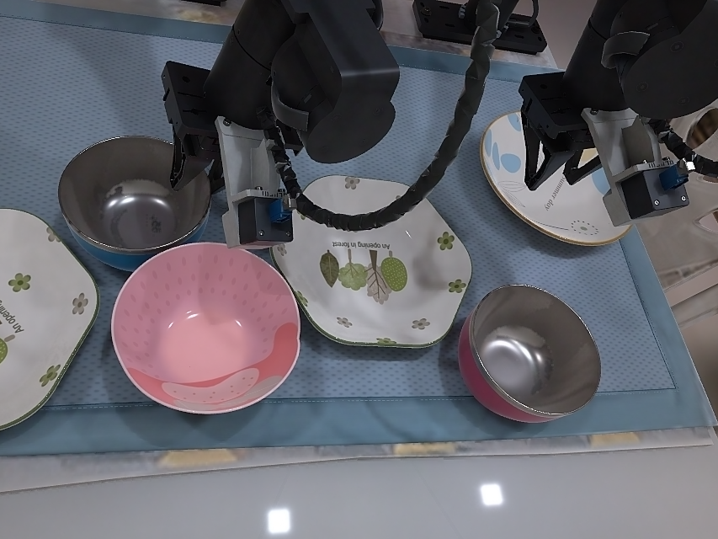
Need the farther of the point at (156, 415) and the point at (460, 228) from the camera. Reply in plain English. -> For the point at (156, 415) versus the point at (460, 228), the deeper object is the point at (460, 228).
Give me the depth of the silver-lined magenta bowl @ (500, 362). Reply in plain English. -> The camera is separated from the silver-lined magenta bowl @ (500, 362) by 20.2 in.
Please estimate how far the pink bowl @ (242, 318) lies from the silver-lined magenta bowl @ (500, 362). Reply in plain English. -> The vector from the pink bowl @ (242, 318) to the silver-lined magenta bowl @ (500, 362) has a length of 9.5 in.
